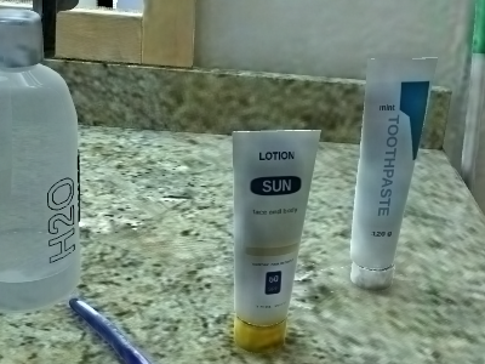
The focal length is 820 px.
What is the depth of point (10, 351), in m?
0.56
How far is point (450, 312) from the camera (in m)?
0.66
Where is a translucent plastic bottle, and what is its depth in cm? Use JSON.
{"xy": [6, 112], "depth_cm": 40.2}
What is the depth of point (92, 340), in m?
0.58
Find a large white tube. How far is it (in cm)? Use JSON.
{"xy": [263, 261], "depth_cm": 55.8}
